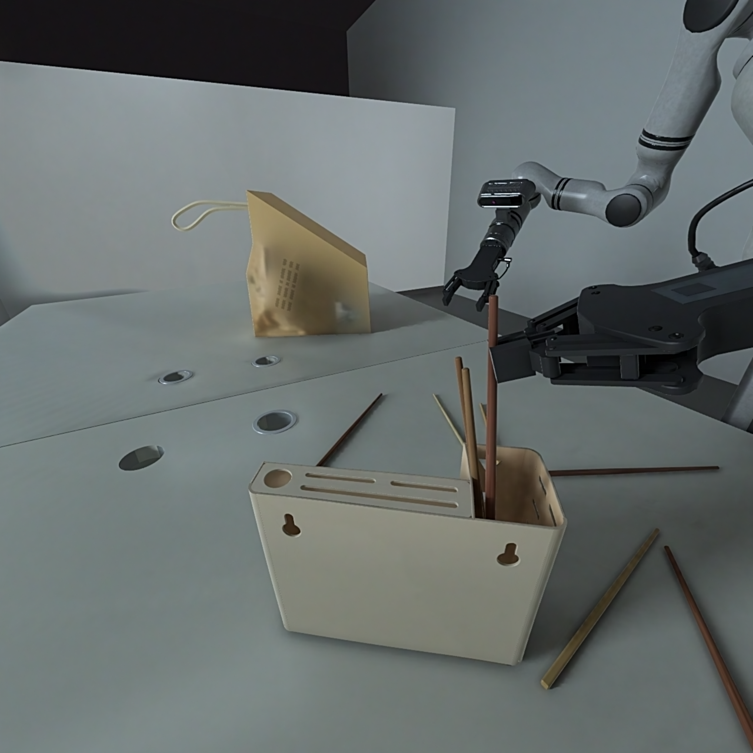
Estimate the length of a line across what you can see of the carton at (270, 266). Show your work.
Physical size ≈ 39.2 cm
Opposite edges: (268, 192), (273, 336)
Size in pixels = √((273 − 268)² + (336 − 192)²) = 144 px
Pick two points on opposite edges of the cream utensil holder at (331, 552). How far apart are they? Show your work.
Physical size ≈ 19.7 cm
Opposite edges: (255, 516), (554, 561)
Size in pixels = √((554 − 255)² + (561 − 516)²) = 302 px
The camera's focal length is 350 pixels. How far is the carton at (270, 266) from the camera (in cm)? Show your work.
Distance = focal length × physical size ÷ size in pixels = 350 × 39.2 ÷ 144 = 95.3 cm
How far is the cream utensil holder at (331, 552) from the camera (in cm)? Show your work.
Distance = focal length × physical size ÷ size in pixels = 350 × 19.7 ÷ 302 = 22.8 cm
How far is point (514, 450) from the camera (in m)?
0.269
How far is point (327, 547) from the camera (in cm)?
24.5
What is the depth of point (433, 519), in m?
0.215
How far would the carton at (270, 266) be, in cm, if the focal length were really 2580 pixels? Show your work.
Distance = focal length × physical size ÷ size in pixels = 2580 × 39.2 ÷ 144 = 702.3 cm
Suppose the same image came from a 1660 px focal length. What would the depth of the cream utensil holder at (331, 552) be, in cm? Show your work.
Distance = focal length × physical size ÷ size in pixels = 1660 × 19.7 ÷ 302 = 108.3 cm
